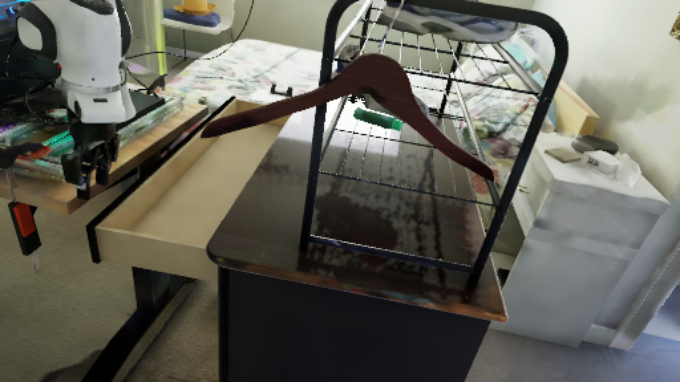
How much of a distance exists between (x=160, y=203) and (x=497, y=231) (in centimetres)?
73.1

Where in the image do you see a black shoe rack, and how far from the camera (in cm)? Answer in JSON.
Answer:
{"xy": [557, 69], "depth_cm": 53.2}

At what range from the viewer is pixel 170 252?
793 millimetres

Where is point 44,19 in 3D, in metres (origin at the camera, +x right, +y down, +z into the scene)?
(-0.461, -0.268, 0.679)

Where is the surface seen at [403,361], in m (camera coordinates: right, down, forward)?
(0.114, 0.309, 0.790)

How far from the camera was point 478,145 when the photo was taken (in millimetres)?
844

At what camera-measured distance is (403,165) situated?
1070 millimetres

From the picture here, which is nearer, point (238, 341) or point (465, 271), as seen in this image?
point (465, 271)

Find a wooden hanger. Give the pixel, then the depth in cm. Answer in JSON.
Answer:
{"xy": [377, 84], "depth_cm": 56.9}

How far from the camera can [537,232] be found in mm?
1488

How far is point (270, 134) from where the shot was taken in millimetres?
1403

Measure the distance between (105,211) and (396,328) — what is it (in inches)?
22.79

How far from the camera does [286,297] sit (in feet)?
2.455

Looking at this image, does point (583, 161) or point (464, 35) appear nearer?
point (464, 35)

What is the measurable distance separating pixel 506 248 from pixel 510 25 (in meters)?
1.385

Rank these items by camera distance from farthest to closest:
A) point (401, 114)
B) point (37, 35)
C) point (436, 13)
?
1. point (436, 13)
2. point (37, 35)
3. point (401, 114)

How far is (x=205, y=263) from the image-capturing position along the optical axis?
795 millimetres

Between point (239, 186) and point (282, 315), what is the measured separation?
43.5 cm

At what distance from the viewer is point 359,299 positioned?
72.9 centimetres
